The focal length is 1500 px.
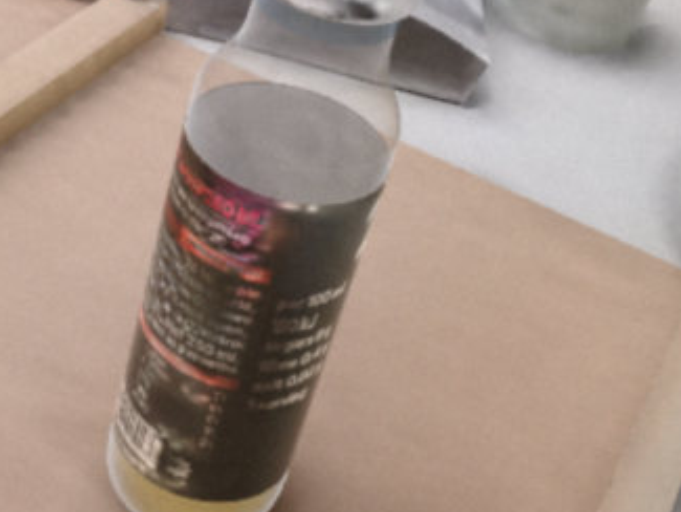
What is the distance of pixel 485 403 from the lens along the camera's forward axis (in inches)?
19.93

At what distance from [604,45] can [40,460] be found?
40.2 cm

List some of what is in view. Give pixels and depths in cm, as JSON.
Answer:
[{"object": "clear bottle", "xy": [187, 416], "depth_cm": 39.7}]

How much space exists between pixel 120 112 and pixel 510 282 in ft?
0.545

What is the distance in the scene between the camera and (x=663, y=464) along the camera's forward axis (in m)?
0.480

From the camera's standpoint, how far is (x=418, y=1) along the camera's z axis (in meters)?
0.341

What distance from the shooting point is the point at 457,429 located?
49.3cm

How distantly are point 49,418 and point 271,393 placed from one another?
0.299 ft

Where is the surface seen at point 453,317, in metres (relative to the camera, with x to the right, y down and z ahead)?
(0.040, 0.022, 0.539)

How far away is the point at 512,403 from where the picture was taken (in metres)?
0.510

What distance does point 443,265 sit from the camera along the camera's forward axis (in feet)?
1.844

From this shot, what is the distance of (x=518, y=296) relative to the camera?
55.8 centimetres

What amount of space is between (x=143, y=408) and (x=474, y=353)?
0.513ft

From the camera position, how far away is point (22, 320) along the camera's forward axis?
0.482 meters

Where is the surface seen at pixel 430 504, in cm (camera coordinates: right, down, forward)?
(2.7, 7.6, 46.3)
